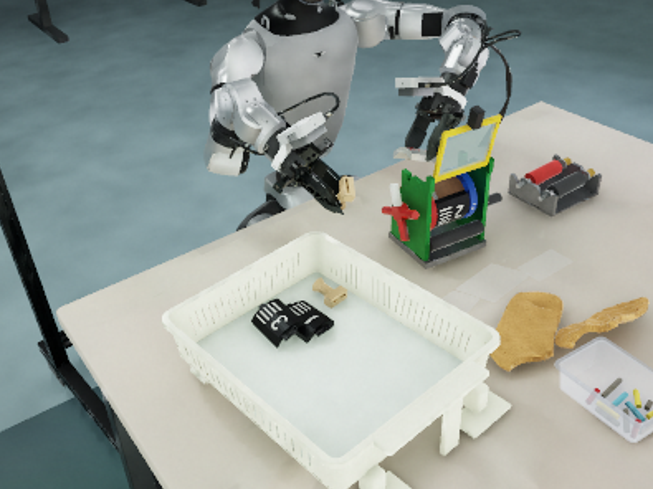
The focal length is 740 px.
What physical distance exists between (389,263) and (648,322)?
38.0cm

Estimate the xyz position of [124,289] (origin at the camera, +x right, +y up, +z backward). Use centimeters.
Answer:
(-32.6, -7.4, -116.5)

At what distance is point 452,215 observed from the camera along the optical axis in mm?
1171

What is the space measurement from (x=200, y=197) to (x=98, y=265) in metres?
0.537

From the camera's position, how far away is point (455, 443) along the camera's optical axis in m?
0.893

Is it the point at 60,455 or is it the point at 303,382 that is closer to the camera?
the point at 303,382

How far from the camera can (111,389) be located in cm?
98.7

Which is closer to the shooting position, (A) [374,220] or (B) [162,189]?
(A) [374,220]

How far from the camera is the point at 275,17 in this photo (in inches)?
51.15

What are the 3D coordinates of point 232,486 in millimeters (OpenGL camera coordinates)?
(-111, -284, -857)

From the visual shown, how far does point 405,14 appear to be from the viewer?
1351mm

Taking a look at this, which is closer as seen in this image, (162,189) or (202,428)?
(202,428)

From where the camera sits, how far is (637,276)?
1156 mm

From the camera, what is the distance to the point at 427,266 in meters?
1.179

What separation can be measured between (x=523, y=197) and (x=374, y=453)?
2.208 feet

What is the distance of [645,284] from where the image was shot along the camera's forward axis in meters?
1.140

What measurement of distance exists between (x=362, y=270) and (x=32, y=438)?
1.314 meters
